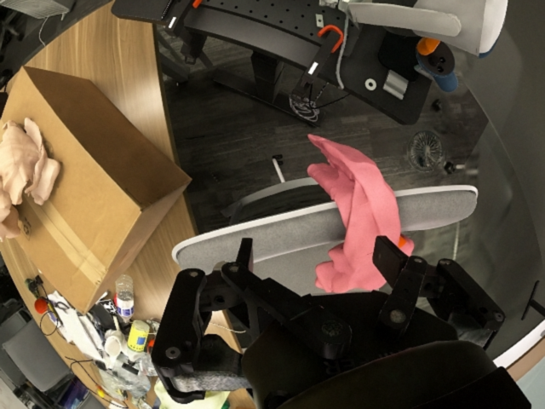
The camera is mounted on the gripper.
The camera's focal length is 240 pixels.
Which object, the spot at <197, 390> or the spot at <91, 142>, has more distance to the camera?
Farther: the spot at <91, 142>
Quick check: how far is the spot at <207, 368> from the spot at <91, 142>? (Unit: centimetres)
I get 42.6 cm.
Less than 9 cm from the camera: is that where the spot at <207, 368> is?
Yep.
Estimate the depth separation of the spot at <152, 184> relative to the spot at <95, 206>. (Unit: centimetres)
8.1 cm behind.
